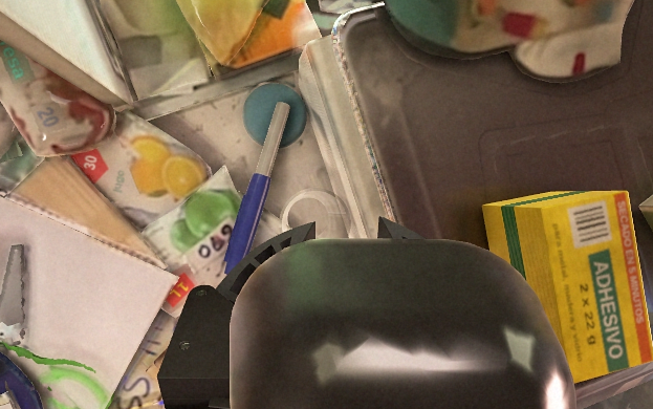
[request] Could you estimate how far the fruit drink packet at (x=140, y=157) is from the camera? Use centimeters. No need to be exact. Tell me briefly.
[reply] The depth of the fruit drink packet at (x=140, y=157) is 32 centimeters.
[request] Could you estimate how far pixel (x=605, y=92) is from the camera? Use centimeters. No need to be exact. Tell me briefly.
[reply] The depth of pixel (x=605, y=92) is 27 centimeters.
[request] Could you estimate how far the craft scissors at (x=14, y=311) is from the camera? Use centimeters. No need to be exact. Tell me briefly.
[reply] The depth of the craft scissors at (x=14, y=311) is 32 centimeters.
[request] Could you estimate how far pixel (x=118, y=16) is from the camera? Use centimeters. No need to be exact. Tell me briefly.
[reply] The depth of pixel (x=118, y=16) is 32 centimeters.
[request] Could you estimate how far the white paper sheet at (x=96, y=329) is from the camera? Use centimeters. No need to be exact. Tell me briefly.
[reply] The depth of the white paper sheet at (x=96, y=329) is 33 centimeters.
